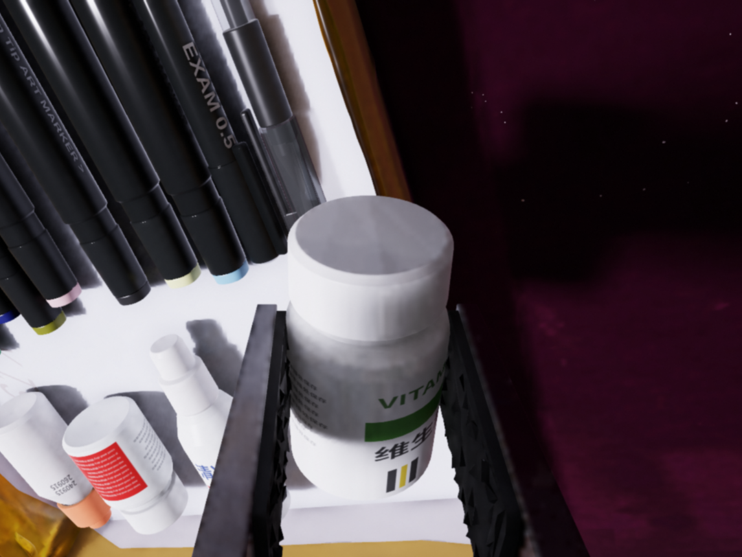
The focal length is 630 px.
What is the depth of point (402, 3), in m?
0.164
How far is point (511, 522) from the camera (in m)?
0.087
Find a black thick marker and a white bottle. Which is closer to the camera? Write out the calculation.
Black thick marker: at (56, 166), depth ≈ 19.6 cm
White bottle: at (131, 481), depth ≈ 26.0 cm
Comparison: 19.6 < 26.0
Answer: black thick marker
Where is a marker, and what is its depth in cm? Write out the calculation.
Pixel: (92, 101)
Edges: (66, 114), (113, 88)
Size in pixels = √((113 − 66)² + (114 − 88)²) = 54 px
True size ≈ 1.6 cm
Depth = focal length × true size / size in pixels = 630 × 1.6 / 54 = 18.7 cm
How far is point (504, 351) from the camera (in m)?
0.222
